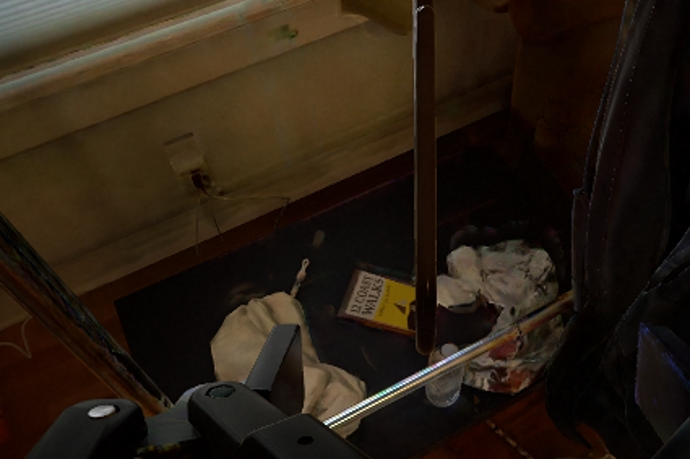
the metal clothes rack @ (43, 295) axial distance ahead of gripper - 0.169 m
required lateral move for the metal clothes rack @ (43, 295) - Left
forward fingertip travel left to the point at (429, 111) - 0.033 m
the point at (429, 111) lateral displacement from the gripper axis - Left 0.010 m
the point at (429, 111) vertical offset from gripper line, tool frame - Up 0.061 m
